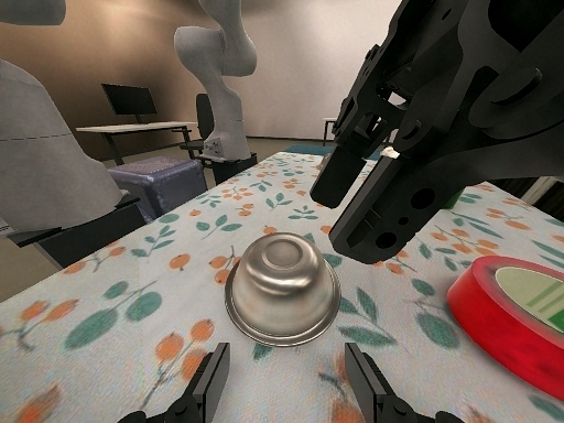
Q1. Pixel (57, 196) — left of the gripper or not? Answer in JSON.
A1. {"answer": true}

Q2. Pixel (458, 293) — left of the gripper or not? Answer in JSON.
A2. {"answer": false}

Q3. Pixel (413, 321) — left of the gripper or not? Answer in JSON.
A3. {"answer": false}

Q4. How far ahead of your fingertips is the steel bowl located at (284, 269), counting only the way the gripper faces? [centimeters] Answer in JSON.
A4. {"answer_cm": 3.4}

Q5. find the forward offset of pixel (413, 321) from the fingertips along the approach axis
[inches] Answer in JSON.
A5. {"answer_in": 1.5}

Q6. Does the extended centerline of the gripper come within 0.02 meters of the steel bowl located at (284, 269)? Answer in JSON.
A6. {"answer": false}

